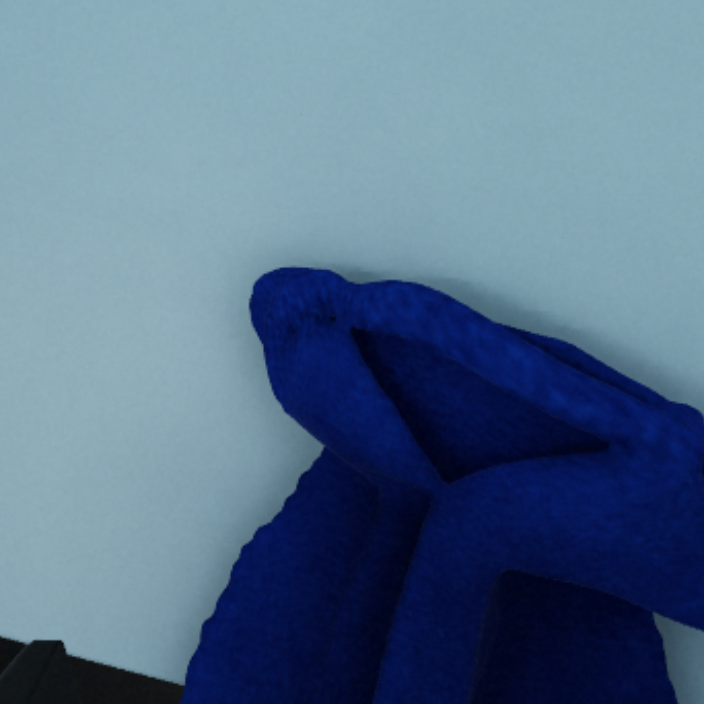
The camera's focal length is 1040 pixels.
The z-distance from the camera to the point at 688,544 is 7.8 in.
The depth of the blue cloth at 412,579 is 7.8 in.
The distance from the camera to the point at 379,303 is 8.0 in.
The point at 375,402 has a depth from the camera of 8.1 in.
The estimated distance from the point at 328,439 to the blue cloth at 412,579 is 1.3 in.
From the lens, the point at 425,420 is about 8.7 in away.
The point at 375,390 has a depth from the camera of 8.1 in.
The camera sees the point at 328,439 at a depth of 8.4 in.
